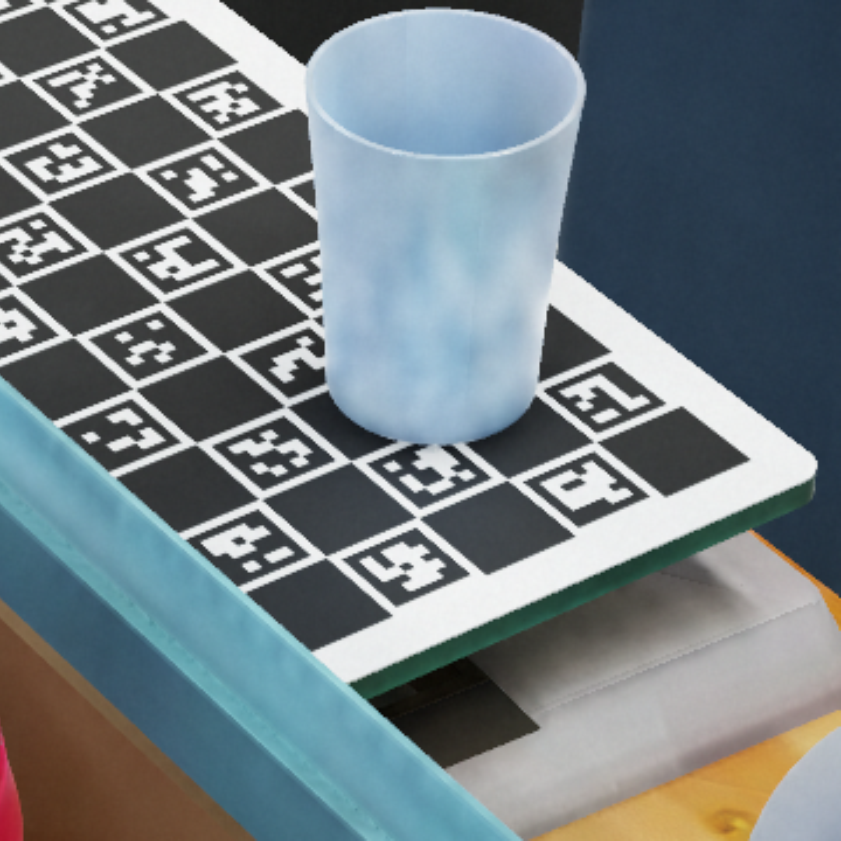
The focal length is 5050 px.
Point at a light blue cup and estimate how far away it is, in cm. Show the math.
Position in the image: (435, 239)
Edges: (386, 436), (457, 9)
Apparent size = √((457 − 386)² + (436 − 9)²) = 433 px
Real size ≈ 7.8 cm
Depth = focal length × real size ÷ apparent size = 5050 × 7.8 ÷ 433 = 91.0 cm
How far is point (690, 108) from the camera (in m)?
1.795
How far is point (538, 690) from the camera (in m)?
0.903
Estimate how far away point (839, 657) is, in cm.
92.8
